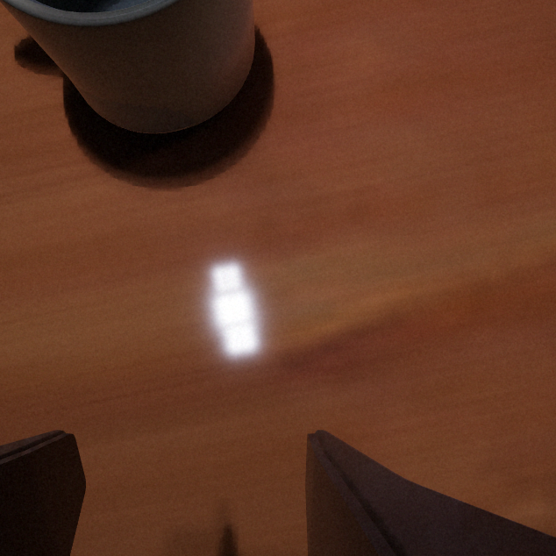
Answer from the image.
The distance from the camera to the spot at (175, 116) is 27.4 cm.
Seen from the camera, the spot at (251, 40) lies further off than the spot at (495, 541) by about 23.3 cm.
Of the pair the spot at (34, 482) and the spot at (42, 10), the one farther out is the spot at (42, 10).
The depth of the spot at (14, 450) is 8.2 cm.
